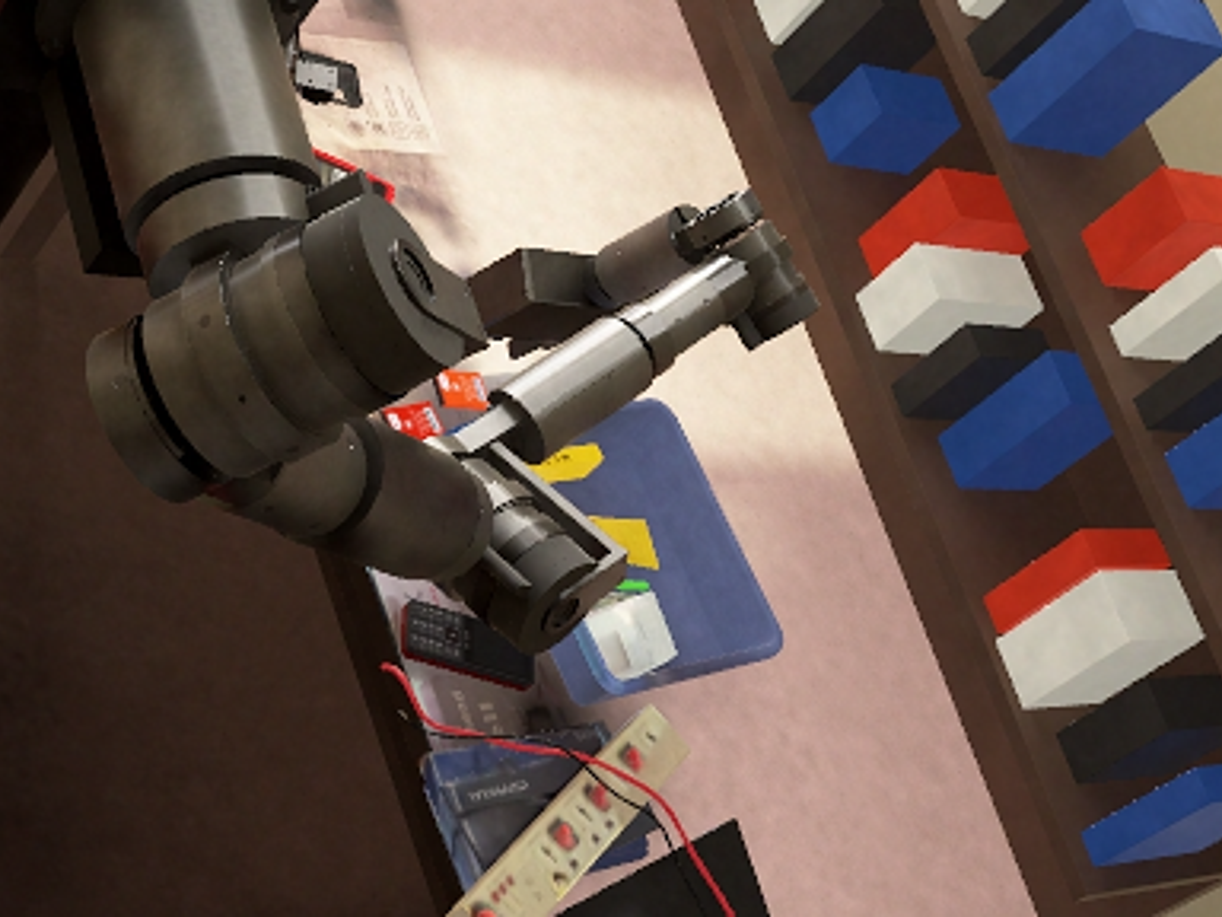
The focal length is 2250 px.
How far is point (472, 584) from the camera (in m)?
1.414
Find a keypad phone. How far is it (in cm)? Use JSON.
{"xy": [469, 635], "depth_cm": 173.9}
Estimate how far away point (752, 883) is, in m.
1.753
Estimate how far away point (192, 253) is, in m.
1.093
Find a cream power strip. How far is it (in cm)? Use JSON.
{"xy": [583, 838], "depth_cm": 163.9}
